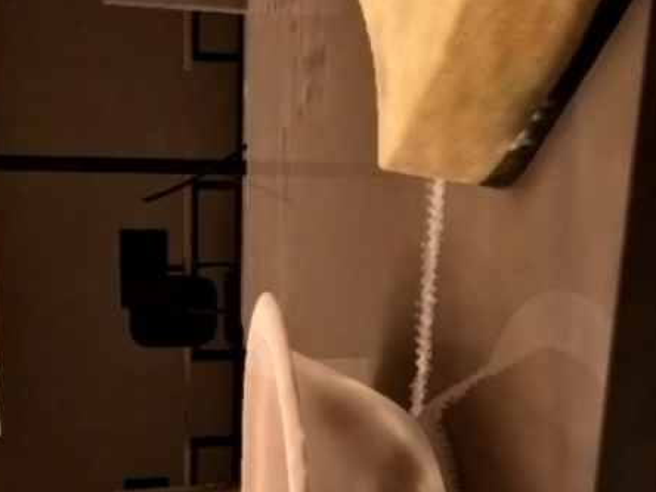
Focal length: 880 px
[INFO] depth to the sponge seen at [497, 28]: 0.155 m
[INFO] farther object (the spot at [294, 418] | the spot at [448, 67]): The spot at [294, 418]
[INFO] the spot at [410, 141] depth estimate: 0.182 m
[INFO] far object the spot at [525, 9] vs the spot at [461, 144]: The spot at [461, 144]
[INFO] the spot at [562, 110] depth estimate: 0.172 m
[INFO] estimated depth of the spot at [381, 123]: 0.192 m
